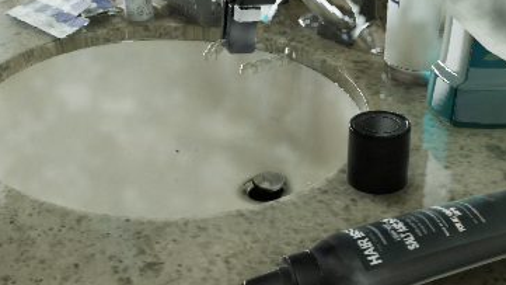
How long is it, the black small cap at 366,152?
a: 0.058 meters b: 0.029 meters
a

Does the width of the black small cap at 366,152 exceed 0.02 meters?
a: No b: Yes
b

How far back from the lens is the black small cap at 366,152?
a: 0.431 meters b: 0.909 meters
a

